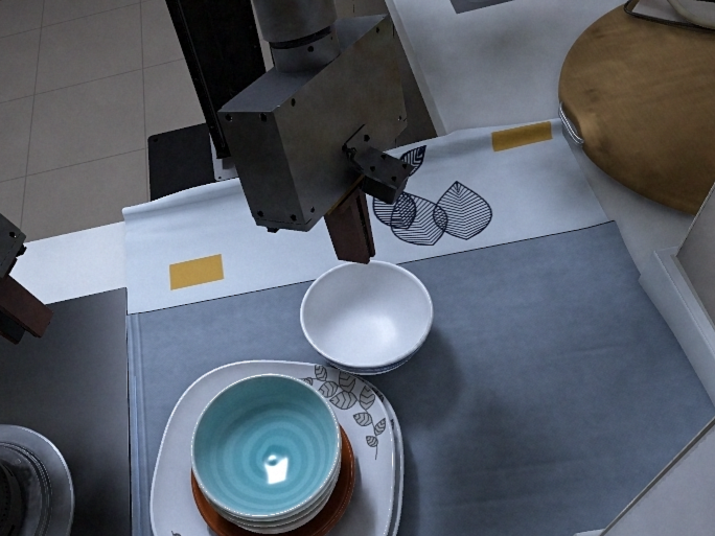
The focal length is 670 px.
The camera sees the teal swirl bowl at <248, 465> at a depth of 55.3 cm.
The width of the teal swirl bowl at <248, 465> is 11.9 cm.
